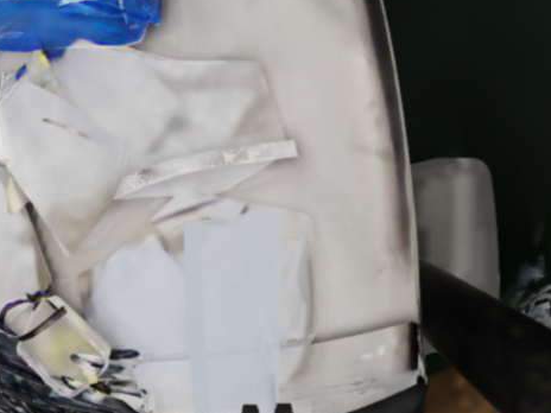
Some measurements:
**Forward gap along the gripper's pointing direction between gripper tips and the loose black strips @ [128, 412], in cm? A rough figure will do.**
14 centimeters

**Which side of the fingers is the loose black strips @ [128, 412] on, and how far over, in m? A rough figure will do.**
left: 0.13 meters

